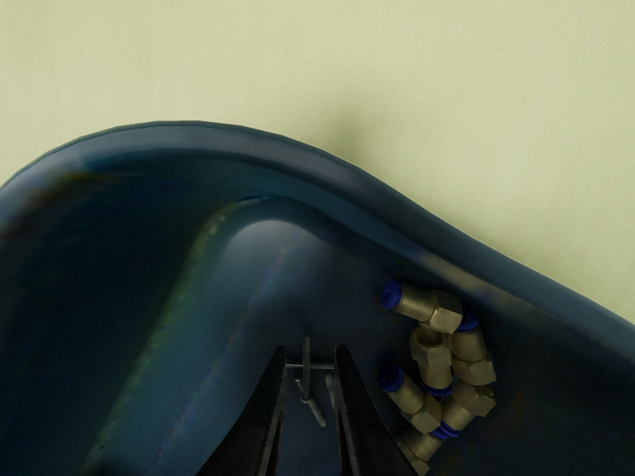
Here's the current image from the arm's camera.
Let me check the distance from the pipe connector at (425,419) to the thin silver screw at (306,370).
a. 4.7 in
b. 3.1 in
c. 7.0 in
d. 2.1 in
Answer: d.
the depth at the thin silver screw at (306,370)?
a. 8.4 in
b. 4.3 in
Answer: b.
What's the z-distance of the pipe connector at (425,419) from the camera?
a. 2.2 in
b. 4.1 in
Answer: b.
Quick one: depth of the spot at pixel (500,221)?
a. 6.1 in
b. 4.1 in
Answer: b.
